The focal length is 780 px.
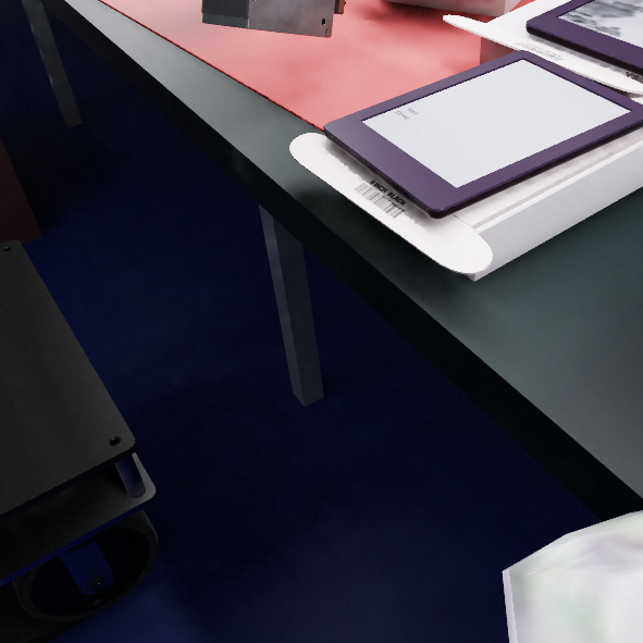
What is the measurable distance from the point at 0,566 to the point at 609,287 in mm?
714

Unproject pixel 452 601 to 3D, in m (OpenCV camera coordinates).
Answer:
(0.180, 0.386, 1.069)

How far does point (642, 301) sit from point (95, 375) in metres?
0.672

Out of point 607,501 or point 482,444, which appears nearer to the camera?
point 607,501

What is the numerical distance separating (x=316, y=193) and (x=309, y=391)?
870 millimetres

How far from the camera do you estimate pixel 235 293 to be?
5.250 feet

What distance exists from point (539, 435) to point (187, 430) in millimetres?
1049

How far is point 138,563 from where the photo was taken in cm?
108.4

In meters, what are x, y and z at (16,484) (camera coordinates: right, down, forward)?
(-0.312, 0.167, 0.800)

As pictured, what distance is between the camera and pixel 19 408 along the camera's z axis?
34.61 inches

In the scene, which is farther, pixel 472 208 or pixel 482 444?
pixel 482 444

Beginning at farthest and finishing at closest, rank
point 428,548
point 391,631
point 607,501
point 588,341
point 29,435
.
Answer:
point 428,548 > point 391,631 > point 29,435 > point 588,341 > point 607,501

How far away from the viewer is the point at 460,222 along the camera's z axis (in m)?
0.396

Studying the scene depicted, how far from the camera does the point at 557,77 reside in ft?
1.581

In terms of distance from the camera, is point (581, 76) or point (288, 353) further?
point (288, 353)

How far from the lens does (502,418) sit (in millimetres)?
379

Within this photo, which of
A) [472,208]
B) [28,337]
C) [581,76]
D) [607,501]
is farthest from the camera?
[28,337]

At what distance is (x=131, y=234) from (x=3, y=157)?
0.309 metres

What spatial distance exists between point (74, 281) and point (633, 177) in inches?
56.04

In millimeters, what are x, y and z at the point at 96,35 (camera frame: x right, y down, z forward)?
(-213, -271, 742)

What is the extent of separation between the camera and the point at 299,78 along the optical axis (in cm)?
60.6

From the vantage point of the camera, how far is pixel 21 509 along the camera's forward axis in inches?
30.90

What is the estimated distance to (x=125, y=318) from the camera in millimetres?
1576
